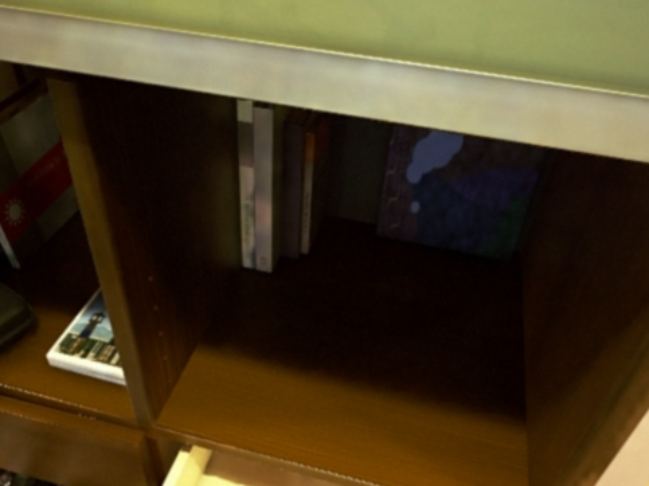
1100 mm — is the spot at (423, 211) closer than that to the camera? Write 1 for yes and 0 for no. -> 1
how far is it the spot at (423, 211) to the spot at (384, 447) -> 306 mm
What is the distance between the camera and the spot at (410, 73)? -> 243 mm
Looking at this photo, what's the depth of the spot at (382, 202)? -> 721 mm
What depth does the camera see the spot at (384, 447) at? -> 514 mm
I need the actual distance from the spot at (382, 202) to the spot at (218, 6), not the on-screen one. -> 486 mm
